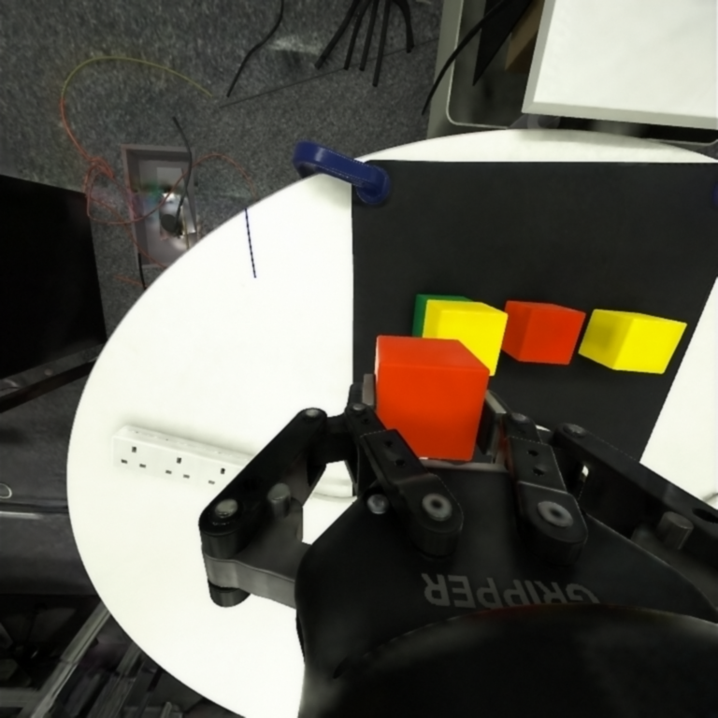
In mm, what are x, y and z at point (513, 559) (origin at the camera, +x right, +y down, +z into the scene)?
(33, 43, 62)

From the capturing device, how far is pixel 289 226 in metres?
0.285

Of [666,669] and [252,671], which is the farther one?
[252,671]

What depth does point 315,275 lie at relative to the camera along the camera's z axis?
300 mm

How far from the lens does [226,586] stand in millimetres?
68

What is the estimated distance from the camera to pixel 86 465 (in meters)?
0.390

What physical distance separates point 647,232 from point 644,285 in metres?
0.052

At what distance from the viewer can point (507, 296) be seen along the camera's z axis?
0.303 m

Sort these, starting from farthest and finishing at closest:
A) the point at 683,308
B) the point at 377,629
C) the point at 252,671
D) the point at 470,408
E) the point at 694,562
1. the point at 252,671
2. the point at 683,308
3. the point at 470,408
4. the point at 694,562
5. the point at 377,629

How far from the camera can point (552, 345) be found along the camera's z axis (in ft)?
0.878

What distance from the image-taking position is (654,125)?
71.2cm

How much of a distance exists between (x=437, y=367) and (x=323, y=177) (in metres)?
0.234

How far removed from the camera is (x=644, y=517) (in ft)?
0.268

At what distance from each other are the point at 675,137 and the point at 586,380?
0.778 m

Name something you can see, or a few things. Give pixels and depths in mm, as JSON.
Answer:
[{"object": "yellow cube", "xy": [625, 331], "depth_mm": 265}, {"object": "red cube", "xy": [547, 341], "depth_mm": 266}, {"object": "white power strip", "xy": [187, 460], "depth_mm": 356}, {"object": "blue clamp", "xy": [374, 191], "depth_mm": 263}]

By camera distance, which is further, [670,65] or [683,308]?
[683,308]

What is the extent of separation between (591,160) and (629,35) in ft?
0.253

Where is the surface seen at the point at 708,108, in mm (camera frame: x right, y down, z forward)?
(274, -196, 227)
